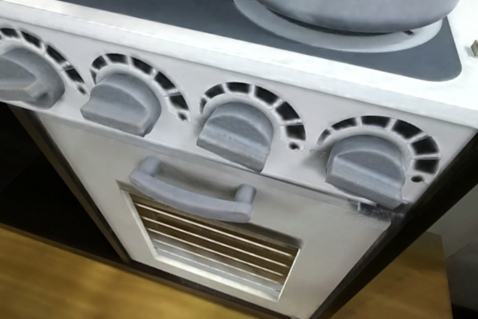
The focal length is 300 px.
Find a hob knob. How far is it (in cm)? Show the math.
Location: (140, 116)
Opposite edges: (114, 128), (132, 76)
Span in pixels = √((132 - 114)² + (128 - 76)²) = 55 px
True span ≈ 3.2 cm
Distance from the camera = focal length × true span / span in pixels = 300 × 3.2 / 55 = 17.5 cm
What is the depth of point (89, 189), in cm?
32.8
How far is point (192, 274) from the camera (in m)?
0.442
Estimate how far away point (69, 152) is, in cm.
28.0
